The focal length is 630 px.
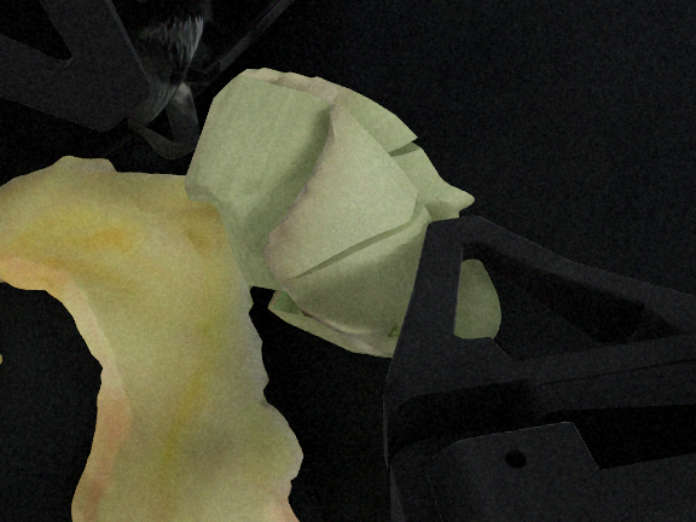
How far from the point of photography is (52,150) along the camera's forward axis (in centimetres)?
37.5

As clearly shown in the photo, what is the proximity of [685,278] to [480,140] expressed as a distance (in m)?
0.125

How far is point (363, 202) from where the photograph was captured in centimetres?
16.2

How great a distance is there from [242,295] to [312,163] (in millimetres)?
196

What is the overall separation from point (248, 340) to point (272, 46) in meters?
0.215

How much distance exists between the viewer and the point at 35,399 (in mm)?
359

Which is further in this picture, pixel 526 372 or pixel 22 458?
pixel 22 458

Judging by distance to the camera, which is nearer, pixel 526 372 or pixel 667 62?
pixel 526 372

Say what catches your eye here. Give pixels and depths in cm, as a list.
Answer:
- pale green towel [344,224]: 16.2 cm

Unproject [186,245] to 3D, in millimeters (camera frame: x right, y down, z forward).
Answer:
(-95, -9, 366)

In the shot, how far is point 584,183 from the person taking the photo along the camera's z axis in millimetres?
313

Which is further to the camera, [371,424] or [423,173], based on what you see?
[371,424]

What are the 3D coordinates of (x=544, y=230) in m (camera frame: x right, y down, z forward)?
(0.101, -0.016, 0.325)

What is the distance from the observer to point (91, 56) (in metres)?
0.118

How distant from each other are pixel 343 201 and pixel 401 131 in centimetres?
4.6

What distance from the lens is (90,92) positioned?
12.3 cm

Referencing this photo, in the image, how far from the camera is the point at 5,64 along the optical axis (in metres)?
0.115

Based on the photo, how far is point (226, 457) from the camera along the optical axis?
1.189ft
